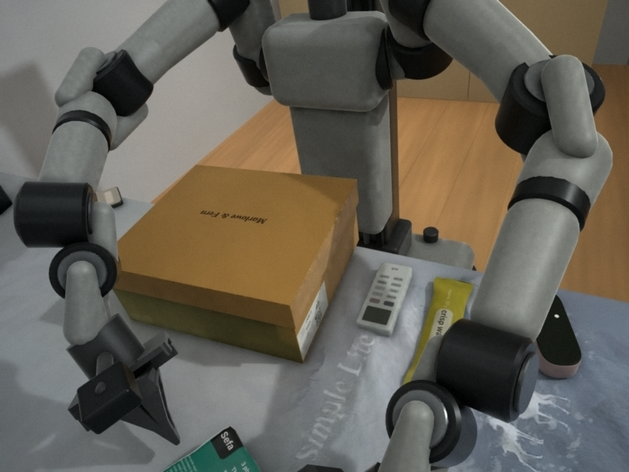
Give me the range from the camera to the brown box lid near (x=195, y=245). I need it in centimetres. approximately 59.3 cm
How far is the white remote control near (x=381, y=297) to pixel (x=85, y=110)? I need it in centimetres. approximately 44.4 cm
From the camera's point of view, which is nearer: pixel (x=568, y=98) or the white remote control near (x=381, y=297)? pixel (x=568, y=98)
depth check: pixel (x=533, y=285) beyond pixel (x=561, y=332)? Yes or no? no
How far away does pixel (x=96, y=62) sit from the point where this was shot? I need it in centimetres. approximately 59.6 cm
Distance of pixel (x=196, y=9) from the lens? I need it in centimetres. approximately 66.2 cm
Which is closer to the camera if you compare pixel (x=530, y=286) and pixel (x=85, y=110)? pixel (x=530, y=286)
